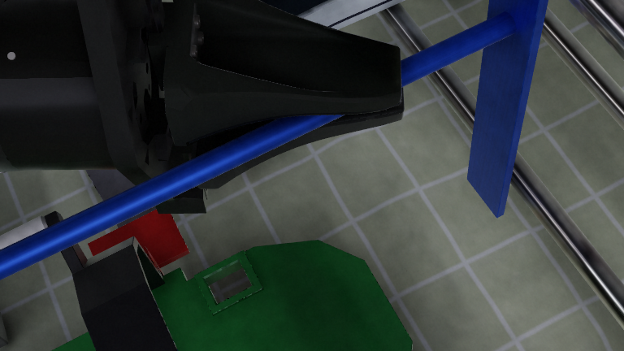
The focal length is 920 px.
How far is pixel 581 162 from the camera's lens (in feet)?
1.595

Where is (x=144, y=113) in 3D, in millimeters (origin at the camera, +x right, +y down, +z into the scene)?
(-56, -21, 308)

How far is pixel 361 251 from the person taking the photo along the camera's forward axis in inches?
18.71

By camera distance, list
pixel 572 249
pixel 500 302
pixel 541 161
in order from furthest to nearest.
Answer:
pixel 541 161 → pixel 500 302 → pixel 572 249

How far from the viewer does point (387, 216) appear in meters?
0.482

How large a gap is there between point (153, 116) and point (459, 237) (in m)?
0.207

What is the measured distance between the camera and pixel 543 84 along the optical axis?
20.12 inches

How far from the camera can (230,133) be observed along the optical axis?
29.7 cm

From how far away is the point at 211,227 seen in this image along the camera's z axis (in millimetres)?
492

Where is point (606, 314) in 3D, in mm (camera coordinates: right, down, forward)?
(142, 67, 446)

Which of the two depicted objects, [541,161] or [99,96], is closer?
[99,96]

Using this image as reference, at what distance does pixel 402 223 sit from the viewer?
18.88 inches

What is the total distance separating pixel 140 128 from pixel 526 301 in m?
0.234

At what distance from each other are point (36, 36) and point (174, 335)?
0.182 metres

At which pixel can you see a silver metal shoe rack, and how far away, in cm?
[525, 178], 40.8 cm

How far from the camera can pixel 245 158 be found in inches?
11.21

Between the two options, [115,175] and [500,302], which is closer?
[500,302]

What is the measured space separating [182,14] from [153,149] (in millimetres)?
54
